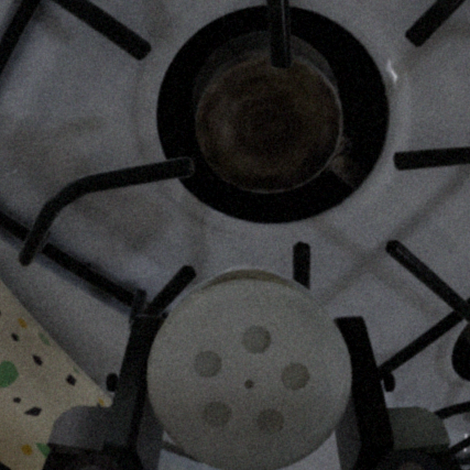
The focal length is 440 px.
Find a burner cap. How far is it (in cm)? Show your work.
Position in the image: (296, 130)
Endpoints: (199, 145), (338, 98)
Size in the image = √((338 - 199)² + (145 - 98)²) = 147 px
True size ≈ 5.9 cm
Depth = focal length × true size / size in the image = 440 × 5.9 / 147 = 17.7 cm
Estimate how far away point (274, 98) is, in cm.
16.4
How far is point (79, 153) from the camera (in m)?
0.19
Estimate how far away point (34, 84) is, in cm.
16.9
